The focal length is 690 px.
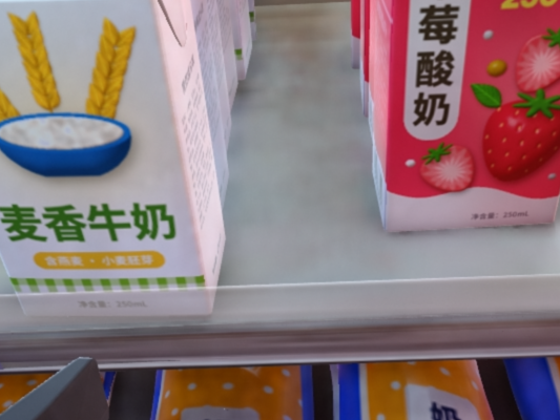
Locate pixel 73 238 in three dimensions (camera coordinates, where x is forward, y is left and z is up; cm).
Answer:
(20.8, 6.2, -0.9)

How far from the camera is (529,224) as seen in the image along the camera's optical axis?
0.252m

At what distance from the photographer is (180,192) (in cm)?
19.6

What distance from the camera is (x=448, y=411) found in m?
0.314

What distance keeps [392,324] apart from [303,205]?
70 mm

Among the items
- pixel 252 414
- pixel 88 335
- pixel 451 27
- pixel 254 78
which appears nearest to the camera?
pixel 451 27

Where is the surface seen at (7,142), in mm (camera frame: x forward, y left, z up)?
(188, 73, 18)

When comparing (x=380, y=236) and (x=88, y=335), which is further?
(x=380, y=236)

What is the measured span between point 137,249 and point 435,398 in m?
0.175

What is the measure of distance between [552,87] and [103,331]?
0.538 ft

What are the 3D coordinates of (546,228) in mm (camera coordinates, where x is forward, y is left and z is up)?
(251, -98, -7)

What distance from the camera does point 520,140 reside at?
228mm

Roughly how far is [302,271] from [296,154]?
0.074 m

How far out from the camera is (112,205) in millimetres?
199

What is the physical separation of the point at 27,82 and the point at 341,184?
0.456ft

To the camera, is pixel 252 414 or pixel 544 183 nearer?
pixel 544 183

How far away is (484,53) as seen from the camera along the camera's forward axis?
209mm

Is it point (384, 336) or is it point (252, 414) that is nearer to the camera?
point (384, 336)

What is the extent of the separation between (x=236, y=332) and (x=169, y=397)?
0.474ft

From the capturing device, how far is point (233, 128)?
1.052ft

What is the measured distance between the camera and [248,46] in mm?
369

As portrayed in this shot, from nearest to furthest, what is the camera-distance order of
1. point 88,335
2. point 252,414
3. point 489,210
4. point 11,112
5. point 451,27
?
point 11,112 < point 451,27 < point 88,335 < point 489,210 < point 252,414

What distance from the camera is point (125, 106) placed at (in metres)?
0.179
